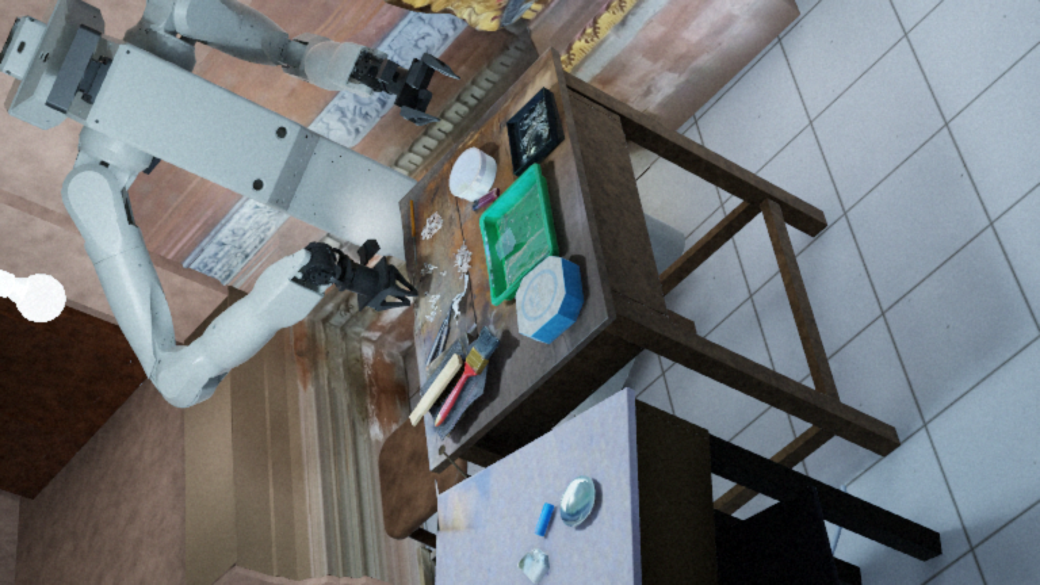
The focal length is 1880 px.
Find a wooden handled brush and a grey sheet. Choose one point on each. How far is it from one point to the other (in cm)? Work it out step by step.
Wooden handled brush: at (434, 397), depth ≈ 350.9 cm
Grey sheet: at (465, 396), depth ≈ 347.6 cm
Offset across the image ≈ 5.9 cm
Depth offset = 350.9 - 347.6 = 3.3 cm
Total distance = √(offset across the image² + depth offset²) = √(5.9² + 3.3²) = 6.8 cm
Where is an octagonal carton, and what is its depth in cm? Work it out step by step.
Position in the image: (555, 302)
Edges: (532, 338), (566, 260)
Size in the image = √((566 - 532)² + (338 - 260)²) = 85 px
Physical size ≈ 15.3 cm
Depth = focal length × physical size / size in the image = 1880 × 15.3 / 85 = 338.4 cm
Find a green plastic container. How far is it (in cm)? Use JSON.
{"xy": [516, 195], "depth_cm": 362.0}
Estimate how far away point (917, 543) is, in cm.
351.0
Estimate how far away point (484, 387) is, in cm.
343.6
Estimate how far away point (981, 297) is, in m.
3.705
